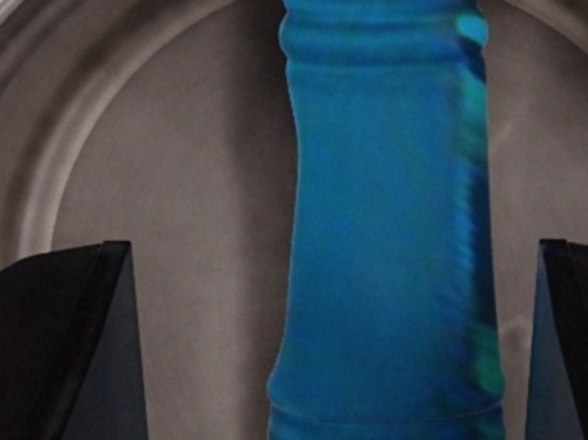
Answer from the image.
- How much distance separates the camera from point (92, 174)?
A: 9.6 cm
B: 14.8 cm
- B
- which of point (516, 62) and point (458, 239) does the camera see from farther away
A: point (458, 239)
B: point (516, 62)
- B
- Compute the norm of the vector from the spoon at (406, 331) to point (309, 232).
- 1.4 cm
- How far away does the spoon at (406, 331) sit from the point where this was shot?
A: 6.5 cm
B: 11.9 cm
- B
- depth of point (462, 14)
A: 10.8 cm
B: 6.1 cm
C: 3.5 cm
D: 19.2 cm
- A
